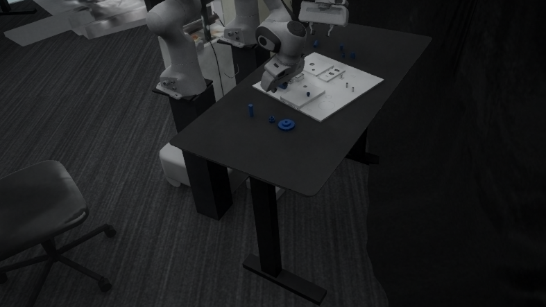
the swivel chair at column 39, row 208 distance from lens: 182 cm
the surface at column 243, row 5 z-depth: 207 cm
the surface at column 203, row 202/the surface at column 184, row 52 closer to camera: the surface at column 184, row 52
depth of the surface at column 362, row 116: 168 cm
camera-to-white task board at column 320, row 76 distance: 188 cm
